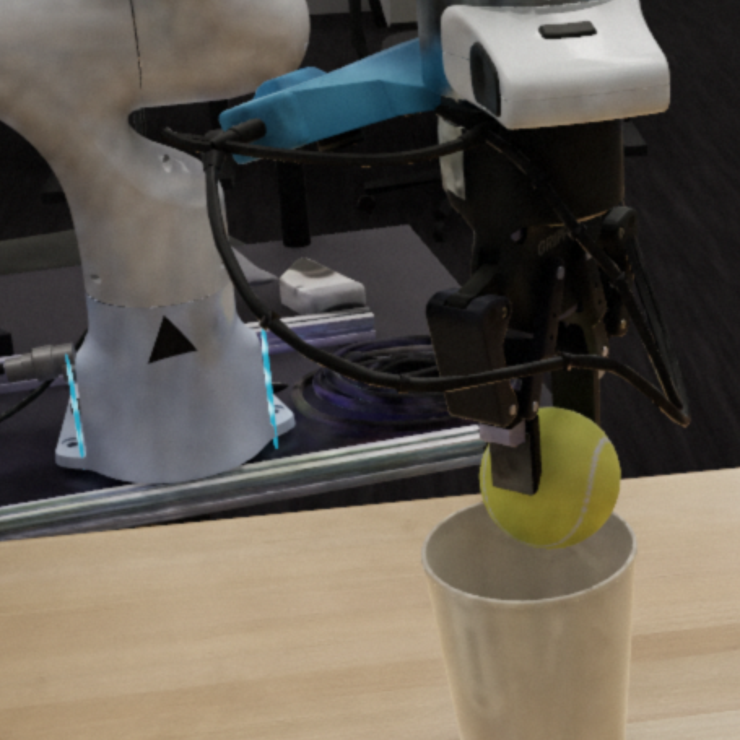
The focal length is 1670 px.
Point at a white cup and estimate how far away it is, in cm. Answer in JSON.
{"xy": [526, 630], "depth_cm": 72.8}
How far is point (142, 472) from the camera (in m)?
1.277
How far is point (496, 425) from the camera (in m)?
0.683
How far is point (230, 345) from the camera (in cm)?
129.0
